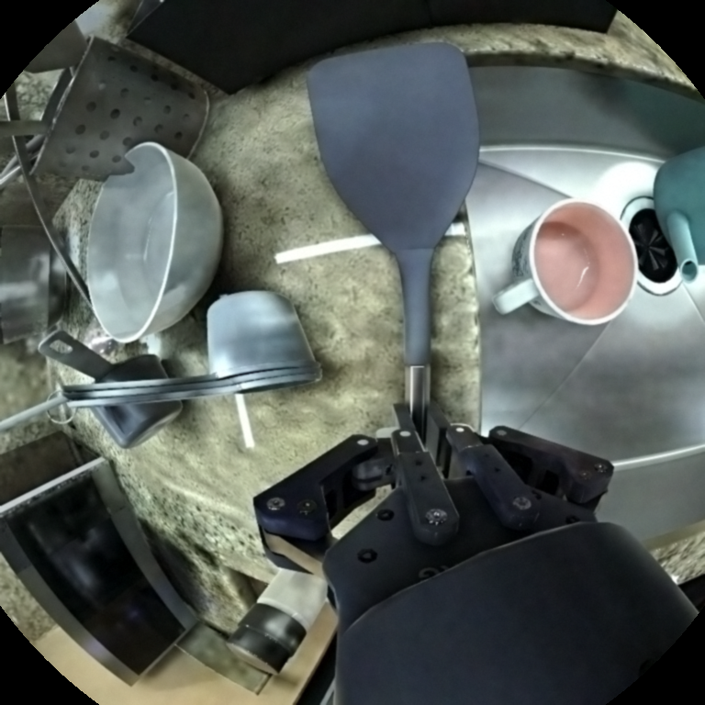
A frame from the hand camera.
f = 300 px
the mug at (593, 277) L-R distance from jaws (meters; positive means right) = 0.21
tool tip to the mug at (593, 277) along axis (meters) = 0.09
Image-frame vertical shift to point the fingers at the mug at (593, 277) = up
